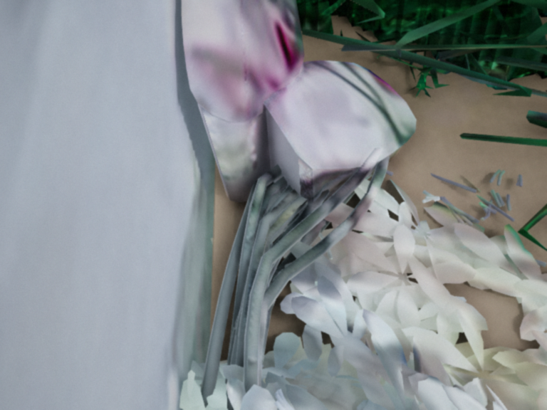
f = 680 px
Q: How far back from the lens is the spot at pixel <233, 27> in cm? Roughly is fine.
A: 20 cm.
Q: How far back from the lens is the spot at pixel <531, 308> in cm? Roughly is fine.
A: 20 cm.
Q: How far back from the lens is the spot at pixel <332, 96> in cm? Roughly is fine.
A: 23 cm.
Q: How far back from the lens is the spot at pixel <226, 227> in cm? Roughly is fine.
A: 23 cm.
